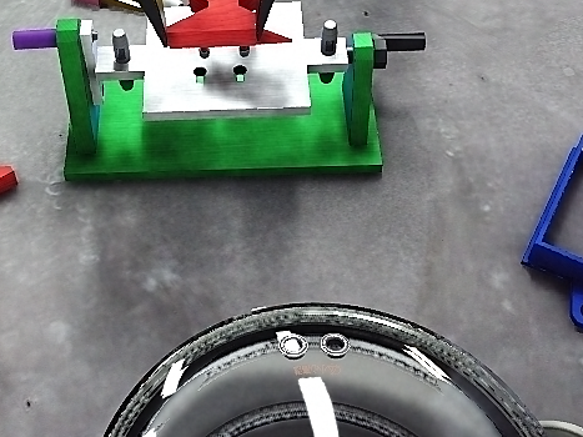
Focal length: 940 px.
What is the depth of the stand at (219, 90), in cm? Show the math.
Actual size ≈ 23.3 cm
Opposite edges: (66, 95), (371, 86)
Size in the image = √((371 - 66)² + (95 - 86)²) = 305 px
Distance = focal length × actual size / size in the image = 940 × 23.3 / 305 = 71.8 cm
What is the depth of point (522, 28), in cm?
82.7
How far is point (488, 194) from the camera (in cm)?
72.0
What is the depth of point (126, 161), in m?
0.751
